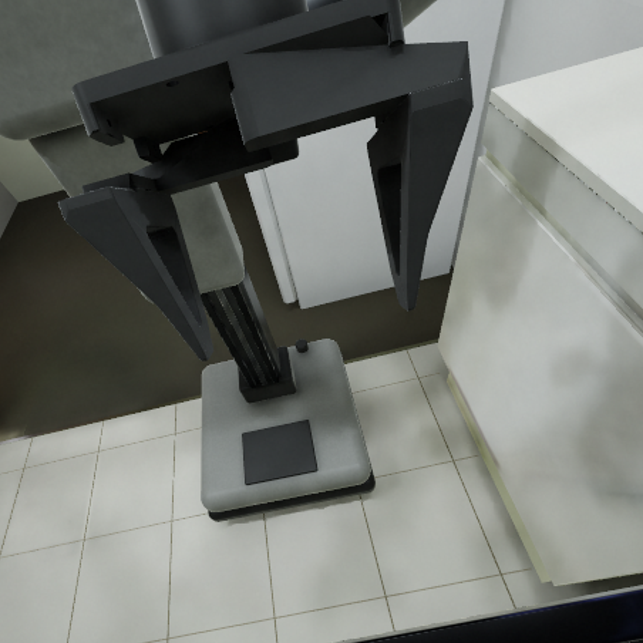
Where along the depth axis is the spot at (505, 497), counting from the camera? 1.03 metres
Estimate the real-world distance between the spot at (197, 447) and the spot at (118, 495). 0.30 metres
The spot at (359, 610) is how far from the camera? 0.92 metres
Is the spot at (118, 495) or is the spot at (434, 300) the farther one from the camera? the spot at (434, 300)
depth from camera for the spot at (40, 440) 1.33 metres
